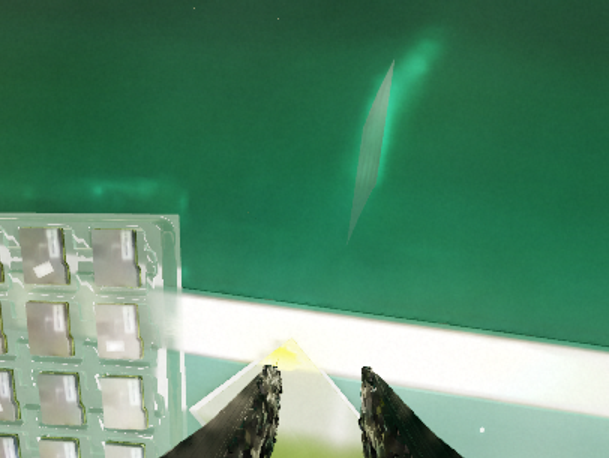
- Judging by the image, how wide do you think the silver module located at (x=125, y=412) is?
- 24 mm.
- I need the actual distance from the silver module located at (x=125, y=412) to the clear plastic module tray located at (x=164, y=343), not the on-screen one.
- 46 mm.
